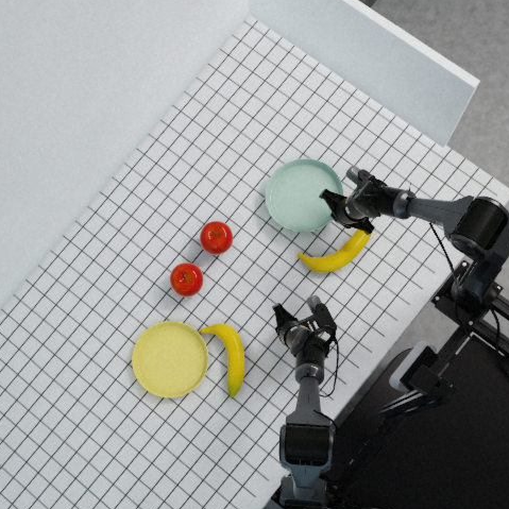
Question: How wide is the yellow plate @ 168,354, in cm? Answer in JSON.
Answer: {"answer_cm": 18}

